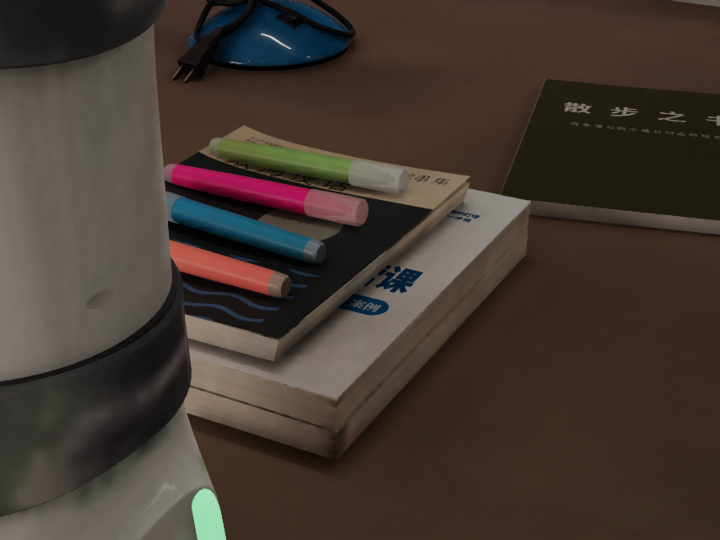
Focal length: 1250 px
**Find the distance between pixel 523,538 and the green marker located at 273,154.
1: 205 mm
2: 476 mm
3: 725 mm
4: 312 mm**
4: 312 mm

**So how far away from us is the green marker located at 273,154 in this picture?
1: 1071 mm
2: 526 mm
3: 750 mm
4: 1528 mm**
3: 750 mm

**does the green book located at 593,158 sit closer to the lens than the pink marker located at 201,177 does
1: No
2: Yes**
1: No

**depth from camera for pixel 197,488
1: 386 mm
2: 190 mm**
1: 386 mm

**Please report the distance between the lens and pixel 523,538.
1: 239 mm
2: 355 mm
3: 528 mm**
3: 528 mm

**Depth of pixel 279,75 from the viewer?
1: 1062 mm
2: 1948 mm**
1: 1062 mm

